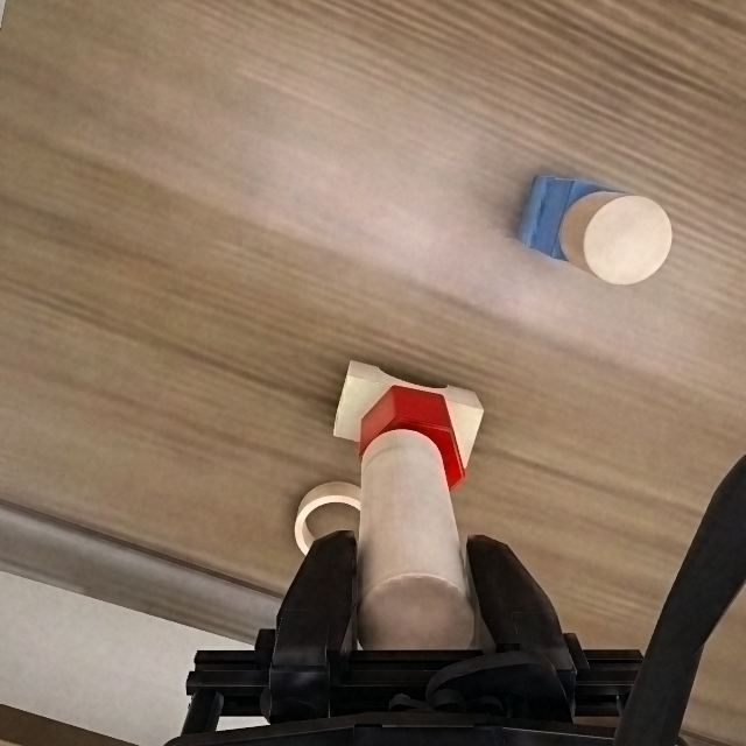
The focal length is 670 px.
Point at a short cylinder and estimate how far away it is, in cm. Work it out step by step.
Position in the image: (635, 227)
Endpoints: (559, 231), (671, 245)
Apparent size = sqrt((671 - 559)**2 + (245 - 231)**2) = 113 px
Actual size ~ 3.9 cm
Distance = focal length * actual size / apparent size = 670 * 3.9 / 113 = 23.1 cm
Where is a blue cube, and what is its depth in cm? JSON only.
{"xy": [571, 190], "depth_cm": 23.9}
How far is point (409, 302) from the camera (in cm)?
30.5
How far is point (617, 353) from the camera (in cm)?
31.3
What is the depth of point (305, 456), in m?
0.33
